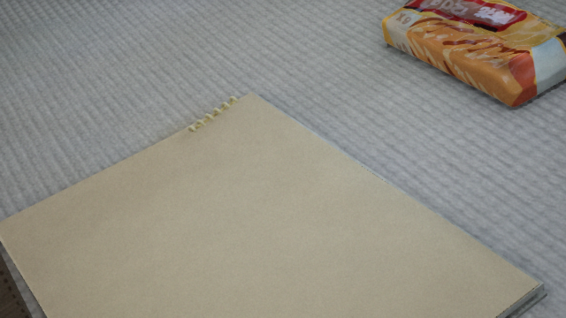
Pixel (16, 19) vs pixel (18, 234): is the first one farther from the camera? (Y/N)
Y.
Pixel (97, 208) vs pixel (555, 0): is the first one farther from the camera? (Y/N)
N.
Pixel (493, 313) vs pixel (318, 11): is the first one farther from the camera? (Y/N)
N.
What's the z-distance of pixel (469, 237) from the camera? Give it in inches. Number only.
19.5
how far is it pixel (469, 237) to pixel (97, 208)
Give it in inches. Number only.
9.7
